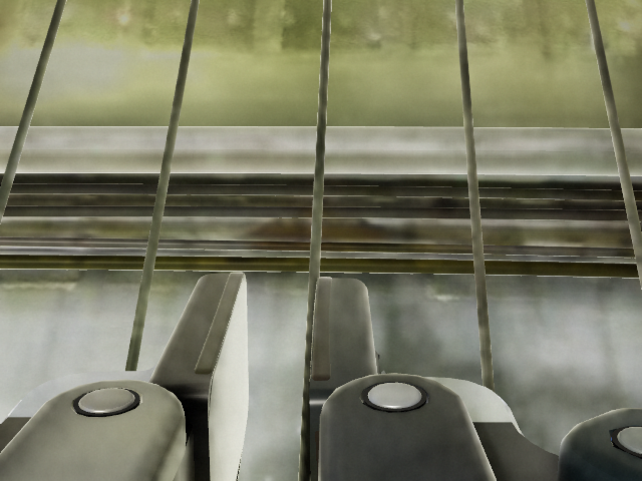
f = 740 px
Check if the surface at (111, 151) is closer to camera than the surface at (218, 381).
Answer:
No.
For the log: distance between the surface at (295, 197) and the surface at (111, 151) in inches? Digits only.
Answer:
1.6
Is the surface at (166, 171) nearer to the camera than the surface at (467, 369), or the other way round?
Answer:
surface at (166, 171)
